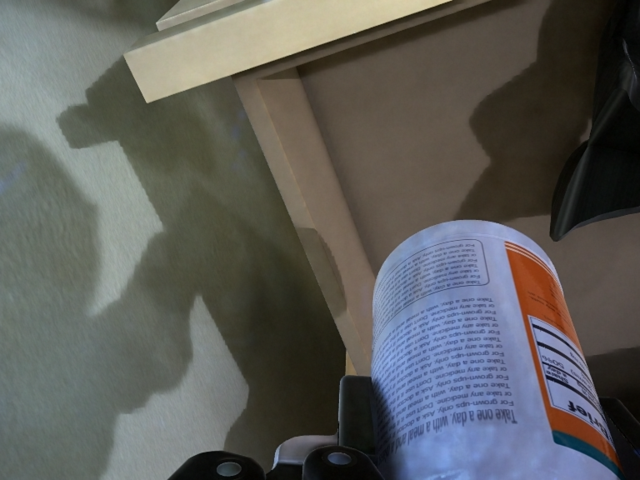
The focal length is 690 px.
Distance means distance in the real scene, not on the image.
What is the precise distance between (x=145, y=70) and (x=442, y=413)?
0.529 ft

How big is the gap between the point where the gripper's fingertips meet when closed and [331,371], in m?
0.646

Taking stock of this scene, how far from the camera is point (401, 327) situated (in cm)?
15.9

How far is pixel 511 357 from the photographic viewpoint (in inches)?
5.44

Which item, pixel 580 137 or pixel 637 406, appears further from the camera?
pixel 637 406

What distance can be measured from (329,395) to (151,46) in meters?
0.591

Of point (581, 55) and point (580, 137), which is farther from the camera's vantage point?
point (580, 137)

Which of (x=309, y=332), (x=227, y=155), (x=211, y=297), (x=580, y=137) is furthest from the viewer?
(x=309, y=332)

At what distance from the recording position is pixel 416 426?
131 mm

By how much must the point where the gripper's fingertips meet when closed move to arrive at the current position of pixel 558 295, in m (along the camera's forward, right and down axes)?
(0.005, 0.022, -0.029)

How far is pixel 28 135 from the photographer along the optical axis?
353 mm

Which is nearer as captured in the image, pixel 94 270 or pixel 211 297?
pixel 94 270

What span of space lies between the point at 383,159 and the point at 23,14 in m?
0.212

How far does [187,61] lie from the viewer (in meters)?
0.233

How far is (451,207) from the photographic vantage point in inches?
15.00

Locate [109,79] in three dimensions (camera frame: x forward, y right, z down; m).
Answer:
(0.455, -0.139, -0.106)

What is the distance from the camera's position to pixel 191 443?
17.07 inches

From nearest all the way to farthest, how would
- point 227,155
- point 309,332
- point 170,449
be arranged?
1. point 170,449
2. point 227,155
3. point 309,332

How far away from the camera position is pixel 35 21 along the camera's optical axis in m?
0.387

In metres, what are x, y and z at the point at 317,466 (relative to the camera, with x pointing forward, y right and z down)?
(0.114, 0.000, 0.037)

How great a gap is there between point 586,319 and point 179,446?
0.257 metres

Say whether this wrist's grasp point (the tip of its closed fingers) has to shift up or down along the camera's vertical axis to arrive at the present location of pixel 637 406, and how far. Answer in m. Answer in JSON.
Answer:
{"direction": "down", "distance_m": 0.066}

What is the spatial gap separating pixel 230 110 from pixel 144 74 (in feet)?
1.513

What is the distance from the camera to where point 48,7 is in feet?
1.329

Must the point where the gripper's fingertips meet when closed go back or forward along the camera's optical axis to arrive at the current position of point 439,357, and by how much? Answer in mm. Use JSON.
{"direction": "back", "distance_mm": 23}

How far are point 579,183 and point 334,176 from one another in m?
0.123

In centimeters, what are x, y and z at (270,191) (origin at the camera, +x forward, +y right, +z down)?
(75.3, -5.4, -5.3)
